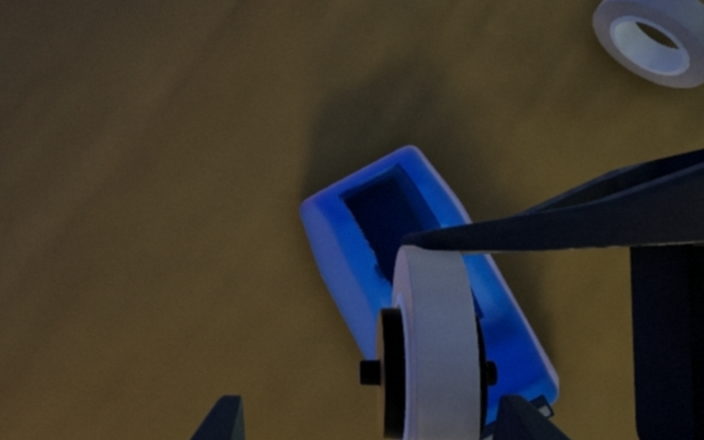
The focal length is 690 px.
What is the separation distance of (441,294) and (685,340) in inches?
3.30

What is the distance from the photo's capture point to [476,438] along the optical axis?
11.0 cm

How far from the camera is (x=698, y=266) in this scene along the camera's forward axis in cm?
16.9

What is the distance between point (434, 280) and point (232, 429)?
4.4 cm

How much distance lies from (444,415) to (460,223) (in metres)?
0.120

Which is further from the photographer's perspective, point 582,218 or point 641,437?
point 641,437

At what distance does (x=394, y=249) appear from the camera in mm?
256

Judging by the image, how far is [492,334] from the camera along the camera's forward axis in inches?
9.20

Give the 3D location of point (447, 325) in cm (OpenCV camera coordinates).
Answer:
(1.5, 1.7, 11.2)

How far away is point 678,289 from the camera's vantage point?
0.559 ft

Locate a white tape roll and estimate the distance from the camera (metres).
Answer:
[442, 288], 0.117 metres

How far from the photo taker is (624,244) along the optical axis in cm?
12.4

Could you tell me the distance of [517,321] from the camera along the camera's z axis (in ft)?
0.772

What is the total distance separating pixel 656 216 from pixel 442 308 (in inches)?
1.67

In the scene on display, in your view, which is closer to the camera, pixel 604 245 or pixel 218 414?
pixel 218 414

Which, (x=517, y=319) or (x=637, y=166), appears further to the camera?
(x=517, y=319)

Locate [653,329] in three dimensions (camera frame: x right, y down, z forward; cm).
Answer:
(7.5, 2.8, 17.8)

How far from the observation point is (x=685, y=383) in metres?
0.168
